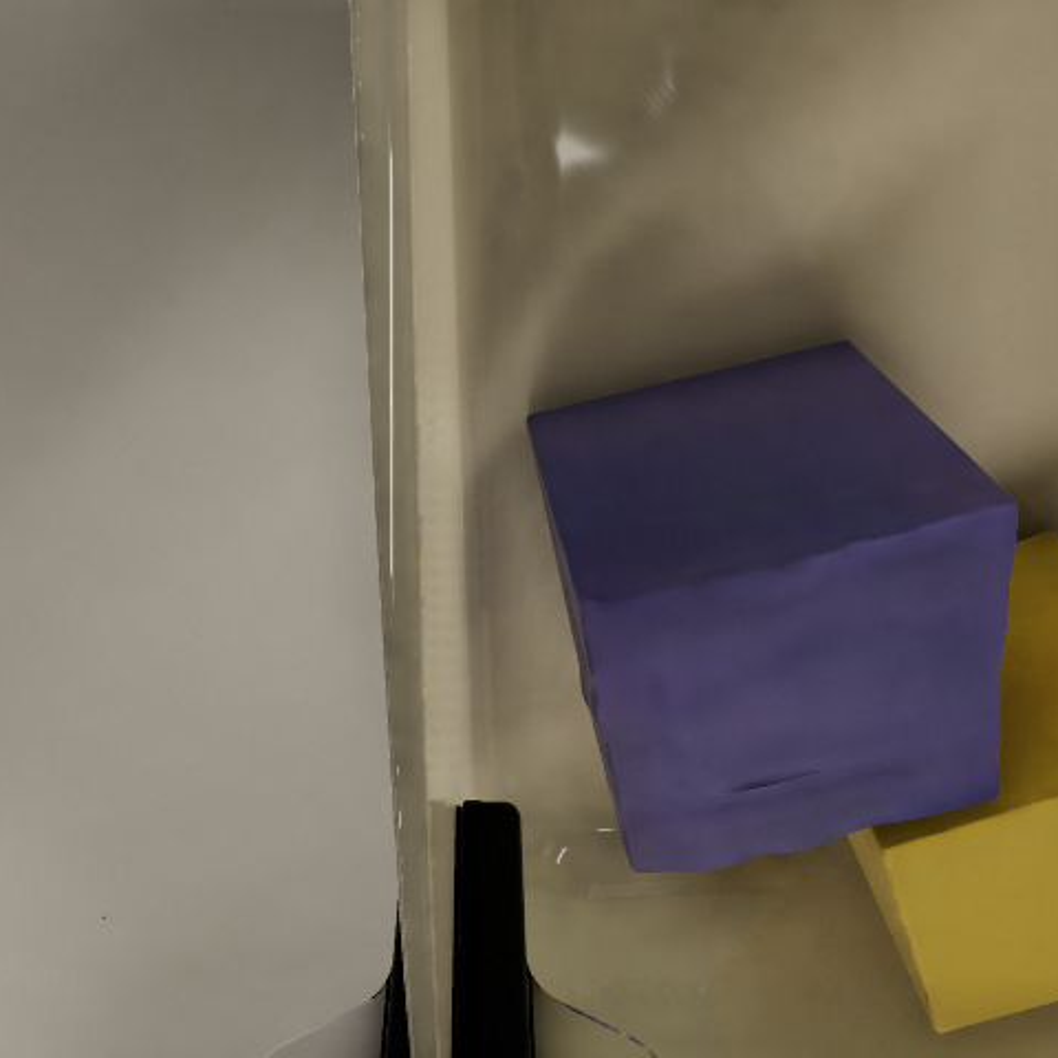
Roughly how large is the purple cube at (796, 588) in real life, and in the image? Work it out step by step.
Actual size ≈ 8.2 cm
Edge pixels: (744, 364), (854, 832)
Size in the image = √((854 − 744)² + (832 − 364)²) = 481 px
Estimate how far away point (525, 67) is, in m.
0.16
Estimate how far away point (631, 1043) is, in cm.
9.7
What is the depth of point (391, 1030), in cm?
9.7
